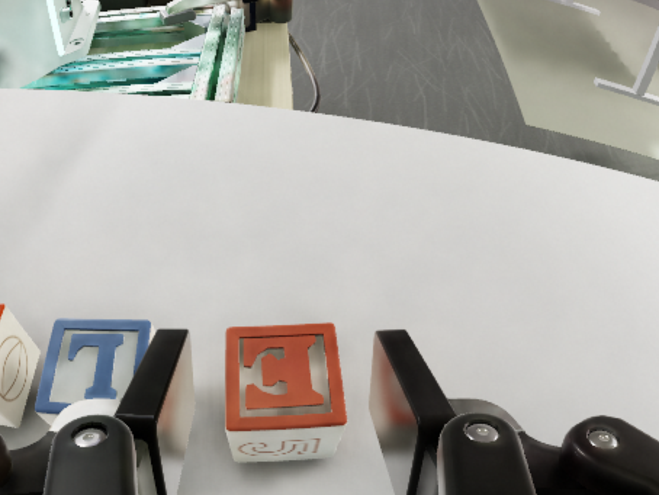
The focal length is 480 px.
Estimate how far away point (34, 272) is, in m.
0.178
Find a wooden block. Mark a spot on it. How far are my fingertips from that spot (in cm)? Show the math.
Where the fingertips would meet: at (282, 368), depth ≈ 10.8 cm
Wooden block: at (276, 417), depth ≈ 11.1 cm
Ahead = object depth - fingertip depth = 11.1 - 10.8 = 0.3 cm
Right of the fingertips ≈ -0.1 cm
Down from the fingertips ≈ 1.3 cm
Straight-line distance = √(ahead² + right² + down²) = √(0.3² + (-0.1)² + 1.3²) = 1.3 cm
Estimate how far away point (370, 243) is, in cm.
18.9
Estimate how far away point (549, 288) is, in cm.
17.3
